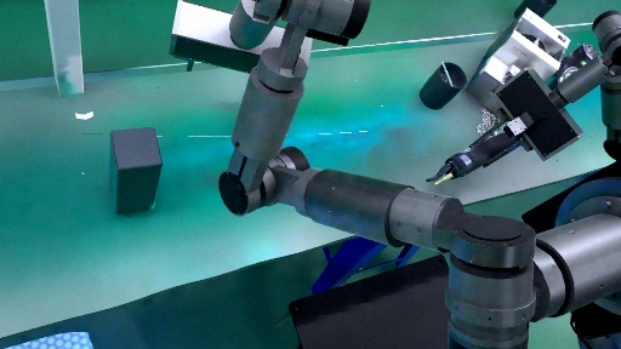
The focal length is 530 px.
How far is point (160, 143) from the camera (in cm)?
96.0
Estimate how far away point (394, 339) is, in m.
1.385
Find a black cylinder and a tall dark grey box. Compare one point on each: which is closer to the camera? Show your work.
Black cylinder: pixel (428, 95), depth ≈ 118.8 cm
Tall dark grey box: pixel (143, 170), depth ≈ 75.8 cm
Compare the depths: 75.8 < 118.8
Closer to the camera: tall dark grey box
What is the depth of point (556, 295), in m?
0.496
